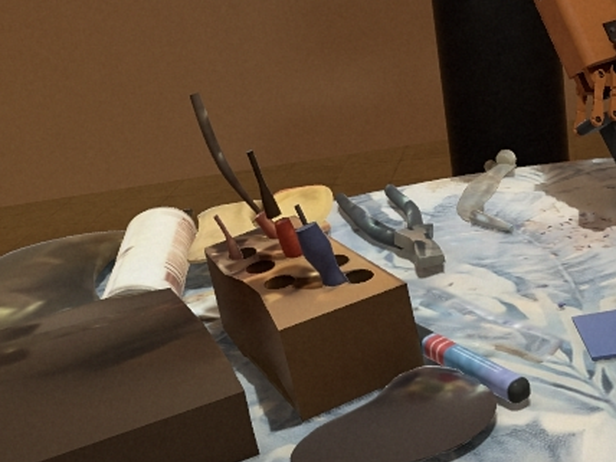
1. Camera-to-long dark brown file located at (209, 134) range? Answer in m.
0.766 metres, roughly.
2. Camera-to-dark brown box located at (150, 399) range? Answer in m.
0.638 metres, roughly.
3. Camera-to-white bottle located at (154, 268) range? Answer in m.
0.835 metres, roughly.
